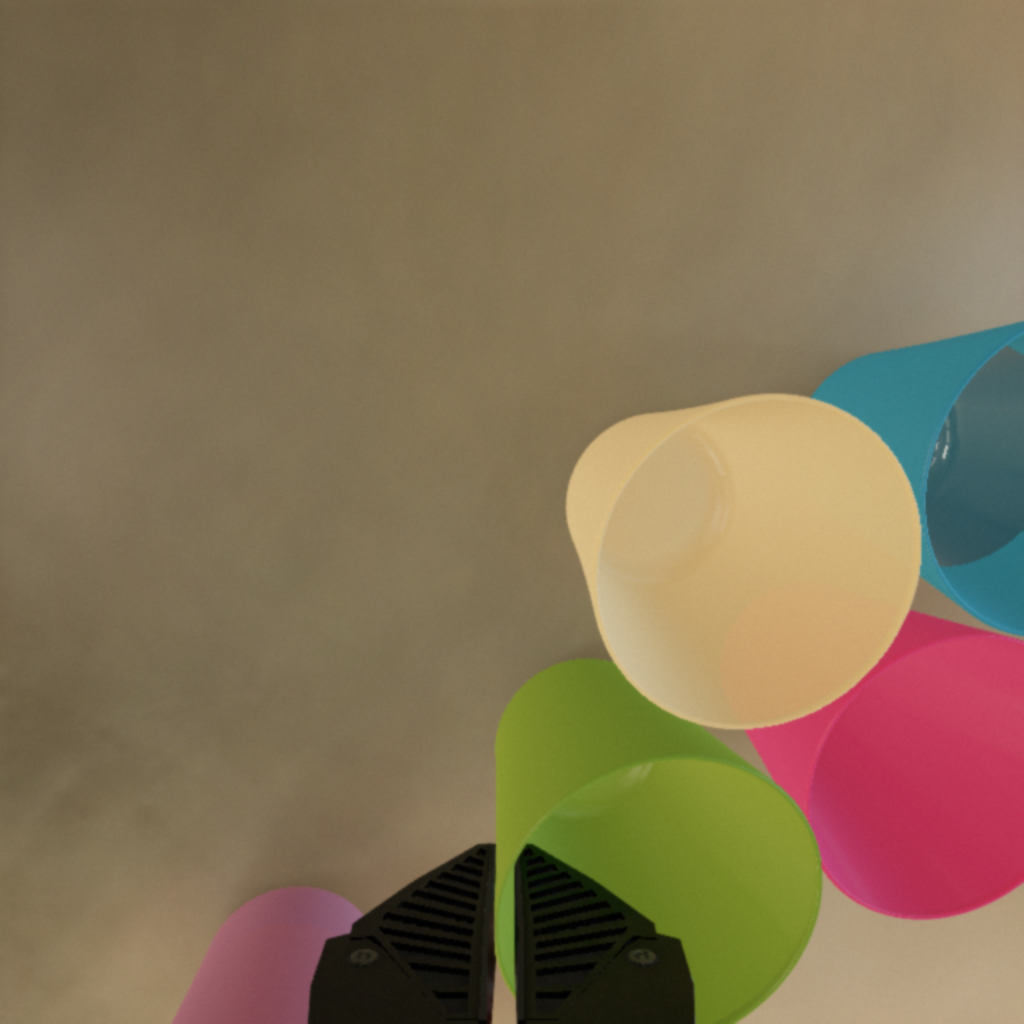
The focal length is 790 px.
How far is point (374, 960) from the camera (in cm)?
13.6
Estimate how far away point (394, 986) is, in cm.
12.9
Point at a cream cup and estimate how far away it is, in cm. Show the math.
Location: (788, 536)
Endpoints: (589, 591), (921, 532)
Apparent size = sqrt((921 - 589)^2 + (591 - 532)^2) = 337 px
True size: about 8.8 cm
Depth = focal length * true size / apparent size = 790 * 8.8 / 337 = 20.6 cm
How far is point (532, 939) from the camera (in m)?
0.142
